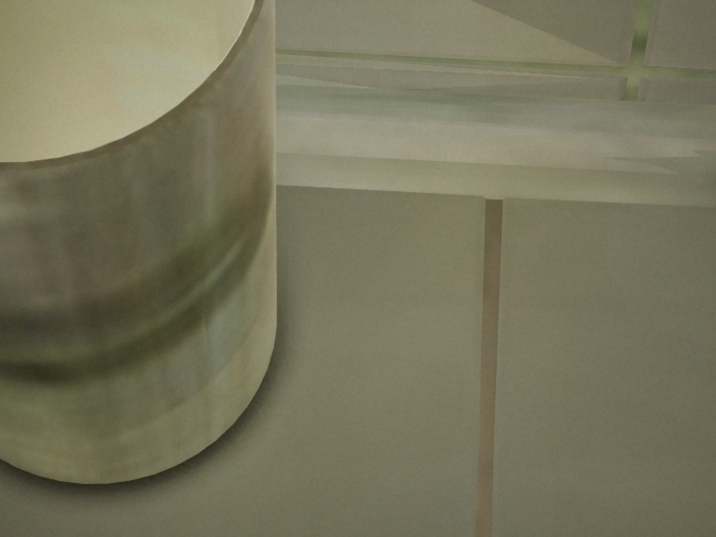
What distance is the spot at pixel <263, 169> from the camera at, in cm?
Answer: 39.3
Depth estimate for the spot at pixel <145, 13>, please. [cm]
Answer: 43.1
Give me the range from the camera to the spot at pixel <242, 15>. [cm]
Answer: 40.2
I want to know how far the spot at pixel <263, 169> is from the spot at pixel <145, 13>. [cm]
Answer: 5.1
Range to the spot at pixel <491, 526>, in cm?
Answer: 46.2
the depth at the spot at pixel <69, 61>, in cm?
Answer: 44.9
